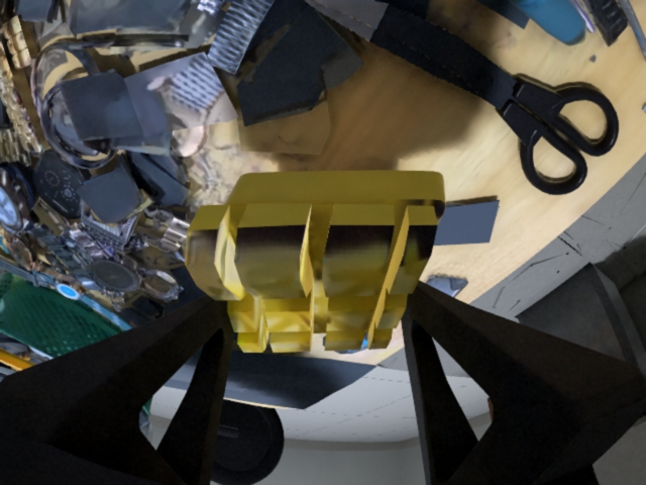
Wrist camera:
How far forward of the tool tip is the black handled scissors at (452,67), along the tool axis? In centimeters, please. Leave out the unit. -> 4.4
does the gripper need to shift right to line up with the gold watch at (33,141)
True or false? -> False.
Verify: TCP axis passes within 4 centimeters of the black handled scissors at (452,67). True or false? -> False.
